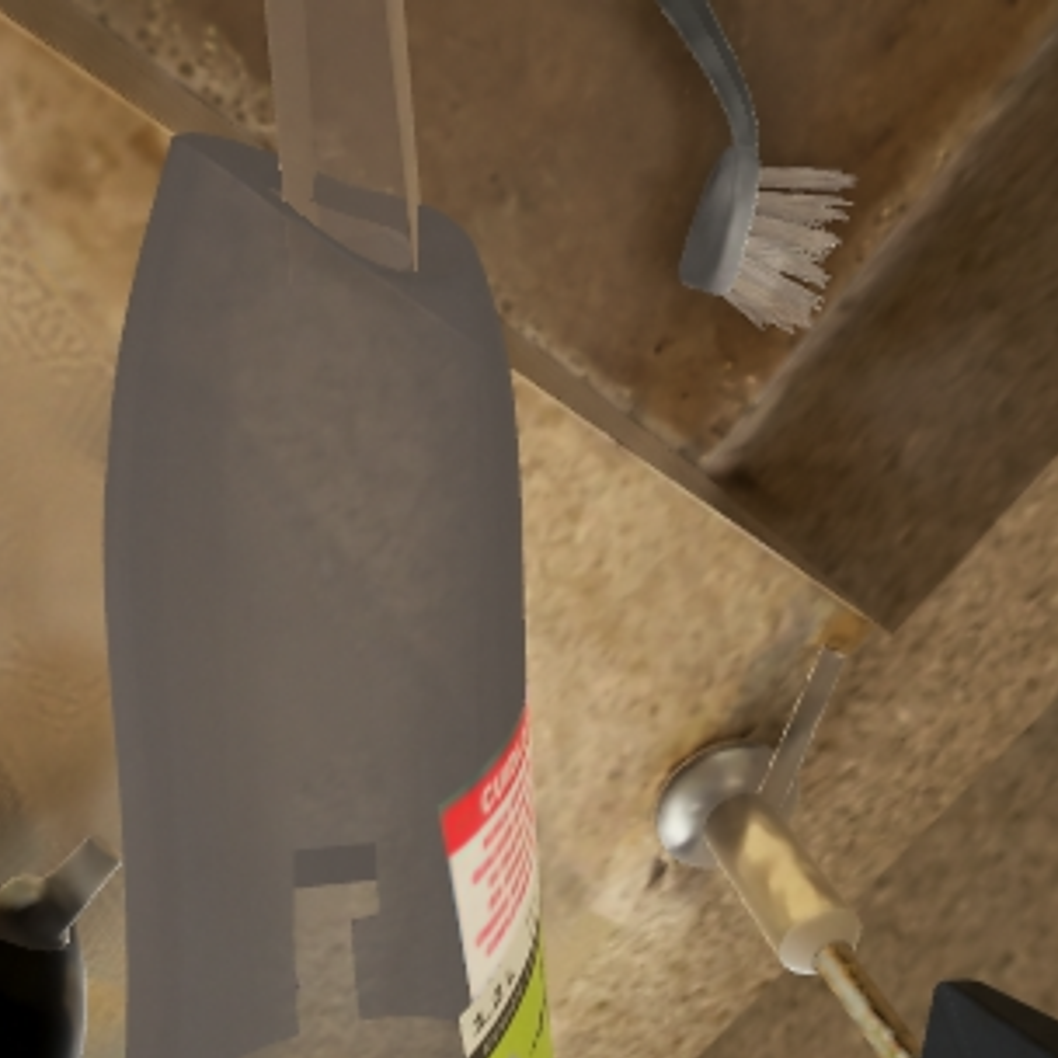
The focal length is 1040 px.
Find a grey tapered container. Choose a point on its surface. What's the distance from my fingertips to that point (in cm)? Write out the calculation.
Where the fingertips would meet: pixel (353, 1045), depth ≈ 8.1 cm
Grey tapered container: pixel (308, 711), depth ≈ 17.7 cm
Ahead = object depth − fingertip depth = 17.7 − 8.1 = 9.6 cm
Right of the fingertips ≈ -1.7 cm
Down from the fingertips ≈ -1.8 cm
Total distance = √(ahead² + right² + down²) = √(9.6² + (-1.7)² + (-1.8)²) = 9.9 cm
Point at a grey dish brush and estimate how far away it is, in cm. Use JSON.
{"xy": [770, 227], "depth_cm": 35.2}
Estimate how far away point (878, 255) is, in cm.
40.3
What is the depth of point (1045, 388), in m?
0.31
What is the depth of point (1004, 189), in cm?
36.2
